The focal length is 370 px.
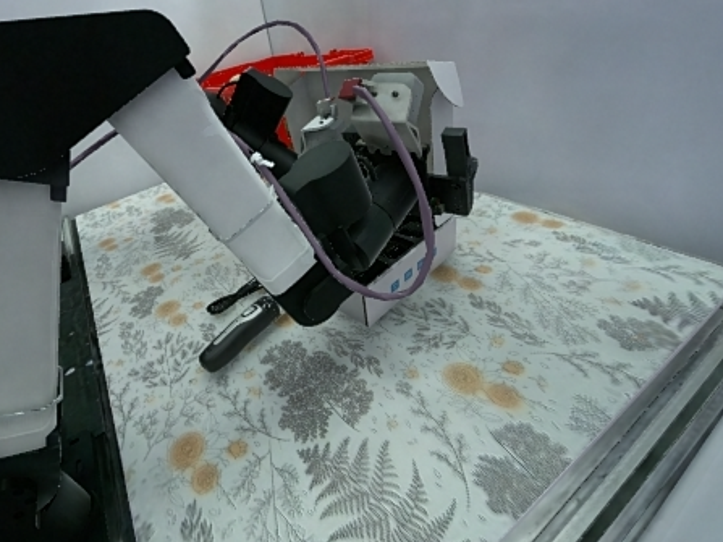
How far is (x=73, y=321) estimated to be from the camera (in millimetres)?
552

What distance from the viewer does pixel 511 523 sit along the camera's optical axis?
0.318 metres

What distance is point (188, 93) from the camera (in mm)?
197

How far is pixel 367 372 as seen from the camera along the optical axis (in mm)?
437

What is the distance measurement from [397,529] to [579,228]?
51.4 centimetres

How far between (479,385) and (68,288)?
0.720 metres

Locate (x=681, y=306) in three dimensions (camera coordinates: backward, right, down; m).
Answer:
(-0.488, 0.354, 0.039)

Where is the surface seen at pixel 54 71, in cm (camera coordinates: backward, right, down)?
(-14.7, -14.2, -9.2)

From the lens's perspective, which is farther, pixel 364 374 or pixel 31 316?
pixel 364 374

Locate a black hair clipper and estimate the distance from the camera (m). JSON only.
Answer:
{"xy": [259, 313], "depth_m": 0.475}

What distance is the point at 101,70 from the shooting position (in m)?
0.158

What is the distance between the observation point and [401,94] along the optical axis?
1.066 ft

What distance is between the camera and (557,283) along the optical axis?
53.3 cm

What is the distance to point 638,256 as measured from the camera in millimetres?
565

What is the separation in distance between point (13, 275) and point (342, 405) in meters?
0.316

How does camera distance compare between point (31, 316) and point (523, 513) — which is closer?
point (31, 316)

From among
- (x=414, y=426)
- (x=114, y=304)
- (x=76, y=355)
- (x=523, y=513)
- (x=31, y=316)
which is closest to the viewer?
(x=31, y=316)

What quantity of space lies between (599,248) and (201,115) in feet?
1.873
